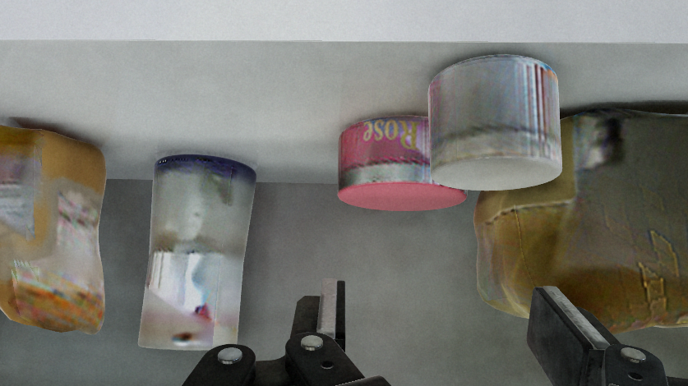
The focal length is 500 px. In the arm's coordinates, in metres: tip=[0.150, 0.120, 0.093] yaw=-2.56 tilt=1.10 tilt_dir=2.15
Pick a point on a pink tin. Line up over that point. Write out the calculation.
Pink tin: pixel (354, 141)
Spot straight below the gripper: (432, 69)
Error right in the image ≈ -0.028 m
Error up in the image ≈ -0.053 m
Image right, in the arm's axes = (cos(yaw), sin(yaw)) = (cos(-2.56), sin(-2.56)) = (-0.836, -0.549)
Image up, in the arm's axes = (-sin(yaw), cos(yaw)) = (0.549, -0.836)
Move = error right * image right + error up * image up = -0.028 * (-0.836, -0.549) + (-0.053) * (0.549, -0.836) = (-0.006, 0.060) m
Target = tip + move = (0.150, 0.120) + (-0.006, 0.060) = (0.144, 0.180) m
Length of the move = sqrt((-0.006)^2 + 0.060^2) = 0.060 m
Lined up already (within 0.02 m)? 0.060 >= 0.02, so no
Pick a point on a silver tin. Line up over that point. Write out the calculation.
Silver tin: pixel (485, 86)
Spot straight below the gripper: (432, 69)
Error right in the image ≈ 0.015 m
Error up in the image ≈ 0.015 m (measured parallel to the ground, though from here the point appears below the landing spot)
Image right, in the arm's axes = (cos(yaw), sin(yaw)) = (cos(-2.56), sin(-2.56)) = (-0.836, -0.549)
Image up, in the arm's axes = (-sin(yaw), cos(yaw)) = (0.549, -0.836)
Move = error right * image right + error up * image up = 0.015 * (-0.836, -0.549) + 0.015 * (0.549, -0.836) = (-0.004, -0.021) m
Target = tip + move = (0.150, 0.120) + (-0.004, -0.021) = (0.146, 0.099) m
Length of the move = sqrt((-0.004)^2 + (-0.021)^2) = 0.021 m
Lined up already (within 0.02 m)? 0.021 >= 0.02, so no
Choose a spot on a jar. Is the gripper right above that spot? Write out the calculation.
Jar: pixel (199, 316)
Spot straight below the gripper: (432, 69)
Error right in the image ≈ -0.113 m
Error up in the image ≈ -0.122 m
Image right, in the arm's axes = (cos(yaw), sin(yaw)) = (cos(-2.56), sin(-2.56)) = (-0.836, -0.549)
Image up, in the arm's axes = (-sin(yaw), cos(yaw)) = (0.549, -0.836)
Move = error right * image right + error up * image up = -0.113 * (-0.836, -0.549) + (-0.122) * (0.549, -0.836) = (0.027, 0.164) m
Target = tip + move = (0.150, 0.120) + (0.027, 0.164) = (0.177, 0.284) m
Length of the move = sqrt(0.027^2 + 0.164^2) = 0.166 m
Lined up (within 0.02 m)? 0.166 >= 0.02, so no
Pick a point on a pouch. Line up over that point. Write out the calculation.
Pouch: pixel (57, 205)
Spot straight below the gripper: (432, 69)
Error right in the image ≈ -0.173 m
Error up in the image ≈ -0.069 m
Image right, in the arm's axes = (cos(yaw), sin(yaw)) = (cos(-2.56), sin(-2.56)) = (-0.836, -0.549)
Image up, in the arm's axes = (-sin(yaw), cos(yaw)) = (0.549, -0.836)
Move = error right * image right + error up * image up = -0.173 * (-0.836, -0.549) + (-0.069) * (0.549, -0.836) = (0.107, 0.153) m
Target = tip + move = (0.150, 0.120) + (0.107, 0.153) = (0.257, 0.273) m
Length of the move = sqrt(0.107^2 + 0.153^2) = 0.187 m
Lined up already (within 0.02 m)? 0.187 >= 0.02, so no
